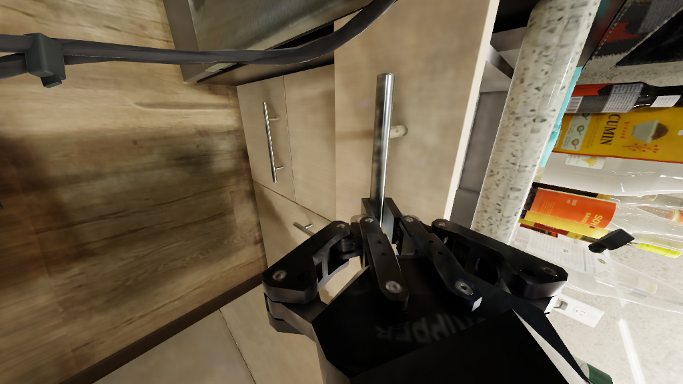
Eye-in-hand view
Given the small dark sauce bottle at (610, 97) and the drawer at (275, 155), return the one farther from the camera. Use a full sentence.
When the small dark sauce bottle at (610, 97) and the drawer at (275, 155) are compared by camera distance, the farther is the drawer.
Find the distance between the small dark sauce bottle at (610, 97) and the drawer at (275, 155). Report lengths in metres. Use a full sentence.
distance from the small dark sauce bottle at (610, 97) to the drawer at (275, 155) is roughly 0.701 m
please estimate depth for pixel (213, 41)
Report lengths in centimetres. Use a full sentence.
The depth of pixel (213, 41) is 36.9 cm.
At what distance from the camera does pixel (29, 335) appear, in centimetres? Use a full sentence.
The camera sees pixel (29, 335) at a depth of 54.8 cm.
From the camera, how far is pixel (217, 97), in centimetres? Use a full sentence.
Pixel (217, 97) has a depth from the camera of 70.9 cm.
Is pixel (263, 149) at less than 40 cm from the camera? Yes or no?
no
